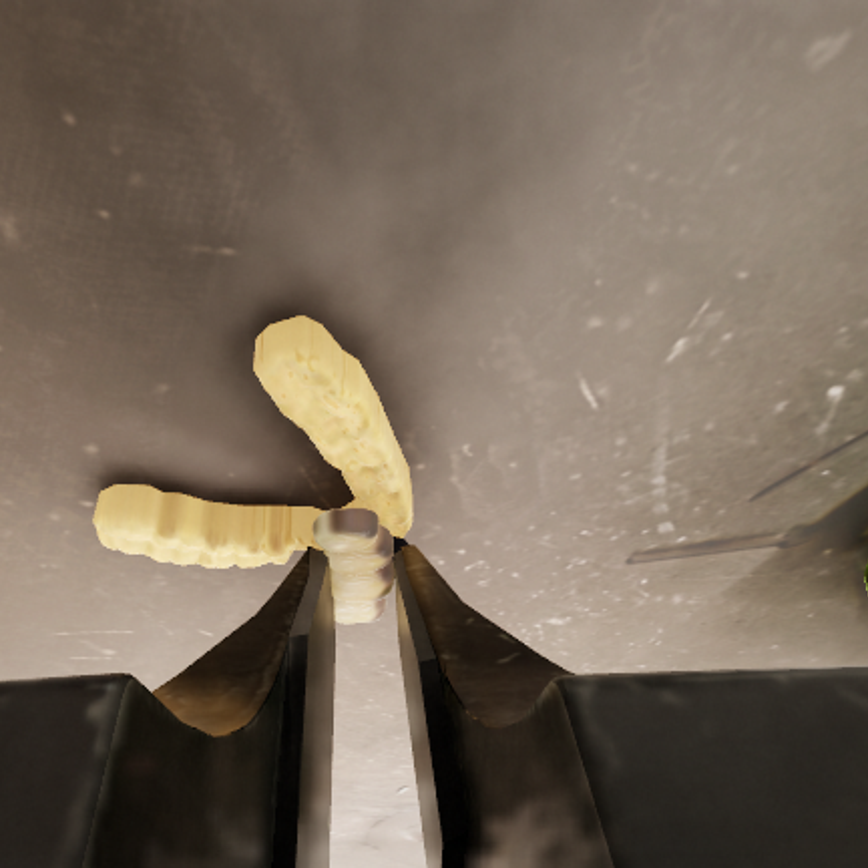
**Question:** What about the yellow dental arch model at (320, 380), within 2 cm of the jaw tips? Return a boolean.
**Answer:** False

